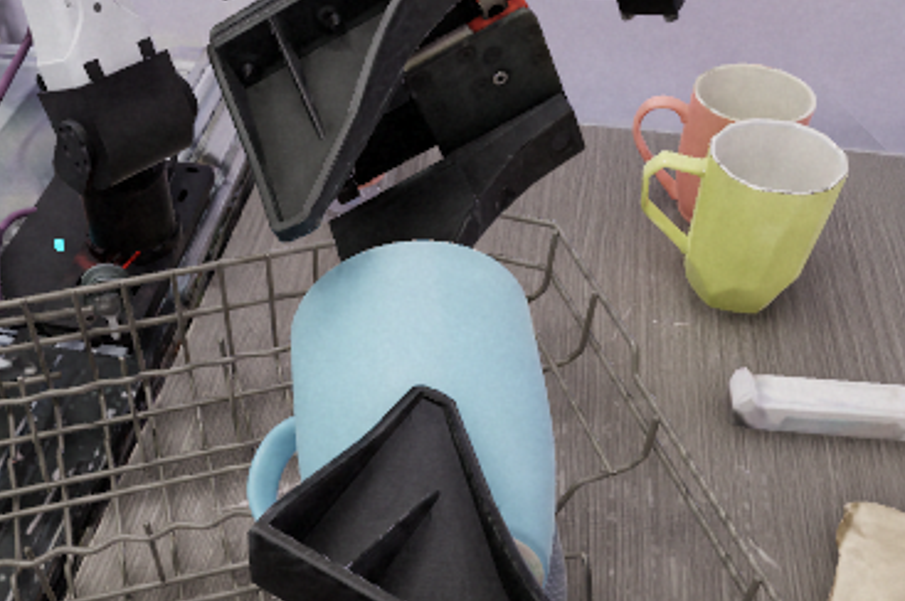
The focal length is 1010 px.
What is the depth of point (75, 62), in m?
0.60
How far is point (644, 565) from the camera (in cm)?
56.3
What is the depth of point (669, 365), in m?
0.67
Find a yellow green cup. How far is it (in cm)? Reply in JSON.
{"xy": [768, 176], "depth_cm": 69.2}
